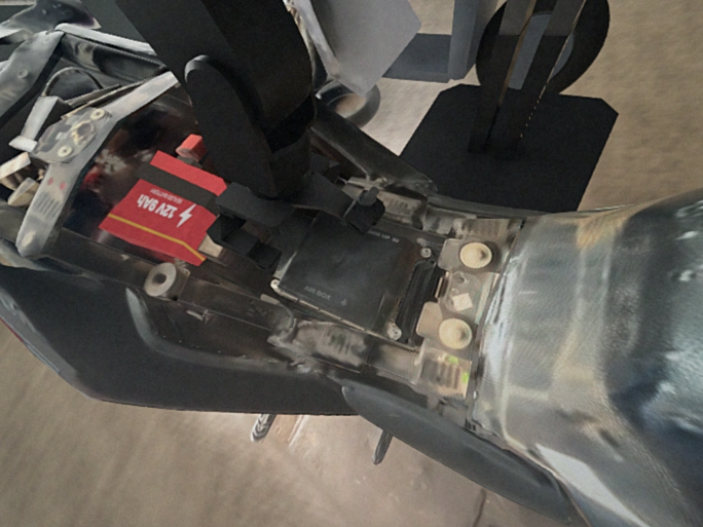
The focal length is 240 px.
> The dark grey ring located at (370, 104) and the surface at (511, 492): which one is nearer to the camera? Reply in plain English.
The surface at (511, 492) is nearer.
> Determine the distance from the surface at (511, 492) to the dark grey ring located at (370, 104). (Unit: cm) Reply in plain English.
162.1 centimetres or so.
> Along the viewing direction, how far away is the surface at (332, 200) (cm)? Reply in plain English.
I'd say 21.2 centimetres.
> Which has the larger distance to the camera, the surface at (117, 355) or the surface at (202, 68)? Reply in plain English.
I'd go with the surface at (117, 355).
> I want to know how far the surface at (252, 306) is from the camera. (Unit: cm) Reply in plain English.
Approximately 25.3 centimetres.
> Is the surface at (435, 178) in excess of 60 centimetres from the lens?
yes
